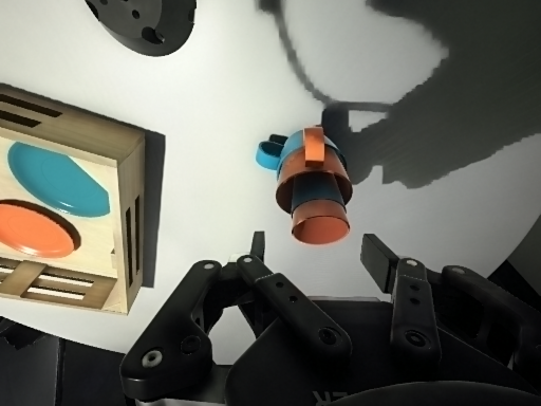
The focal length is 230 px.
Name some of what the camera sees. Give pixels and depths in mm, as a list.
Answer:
- blue cup (276, 159): 190 mm
- small orange cup (318, 214): 153 mm
- orange plate (22, 223): 288 mm

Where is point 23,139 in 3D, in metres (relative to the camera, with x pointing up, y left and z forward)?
(0.046, 0.176, 0.167)

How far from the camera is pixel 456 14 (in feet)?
0.53

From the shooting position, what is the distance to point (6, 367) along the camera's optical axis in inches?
26.89

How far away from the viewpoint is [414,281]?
0.310 feet

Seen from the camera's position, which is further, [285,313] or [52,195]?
[52,195]

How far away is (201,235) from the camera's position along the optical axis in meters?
0.31

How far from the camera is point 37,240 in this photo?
309 mm

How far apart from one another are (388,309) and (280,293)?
4.2 centimetres

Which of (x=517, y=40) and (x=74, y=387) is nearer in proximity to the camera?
(x=517, y=40)

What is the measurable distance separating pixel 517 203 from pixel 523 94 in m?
0.14

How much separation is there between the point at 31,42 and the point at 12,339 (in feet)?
3.16

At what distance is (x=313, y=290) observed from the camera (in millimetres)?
396

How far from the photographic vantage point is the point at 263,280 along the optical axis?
0.09 m

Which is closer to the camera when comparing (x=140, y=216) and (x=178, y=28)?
(x=178, y=28)

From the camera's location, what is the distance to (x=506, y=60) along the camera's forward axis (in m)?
0.18

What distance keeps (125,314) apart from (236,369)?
1.208 feet

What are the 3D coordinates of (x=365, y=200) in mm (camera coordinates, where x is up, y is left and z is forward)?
(3, -108, 268)
